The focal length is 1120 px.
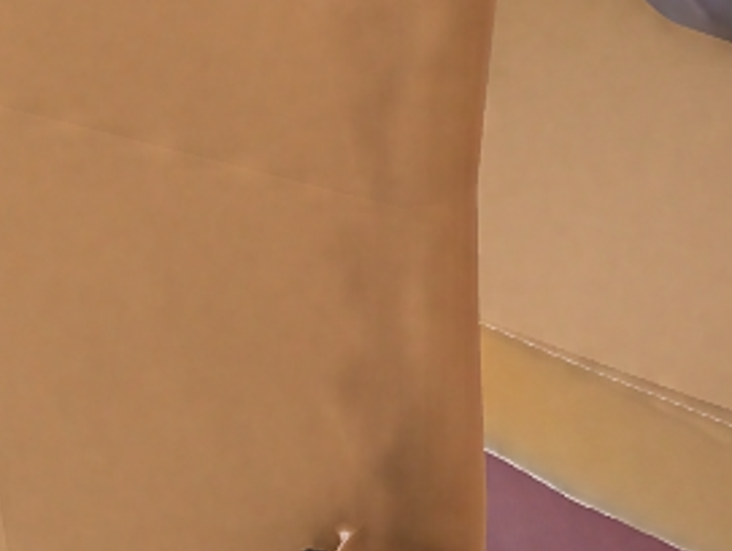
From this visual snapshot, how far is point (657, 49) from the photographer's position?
470mm

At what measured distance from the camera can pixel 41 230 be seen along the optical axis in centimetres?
11.0

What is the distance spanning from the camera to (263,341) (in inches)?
4.00

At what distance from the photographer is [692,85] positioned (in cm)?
45.9

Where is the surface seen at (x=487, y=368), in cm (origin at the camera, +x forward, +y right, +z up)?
(59.3, 6.4, -4.9)

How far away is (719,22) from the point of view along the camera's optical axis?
1.385 feet

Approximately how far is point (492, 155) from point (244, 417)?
1.516 feet

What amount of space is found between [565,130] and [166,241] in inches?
17.10

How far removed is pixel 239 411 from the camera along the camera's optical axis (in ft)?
0.351

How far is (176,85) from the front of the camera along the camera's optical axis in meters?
0.095

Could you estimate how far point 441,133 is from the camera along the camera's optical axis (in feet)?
0.286

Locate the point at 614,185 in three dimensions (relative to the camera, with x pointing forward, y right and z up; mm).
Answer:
(500, 110, 40)

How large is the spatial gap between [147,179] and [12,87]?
17 mm

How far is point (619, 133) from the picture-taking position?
1.618ft

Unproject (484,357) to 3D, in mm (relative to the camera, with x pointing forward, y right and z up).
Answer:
(594, 62, -43)
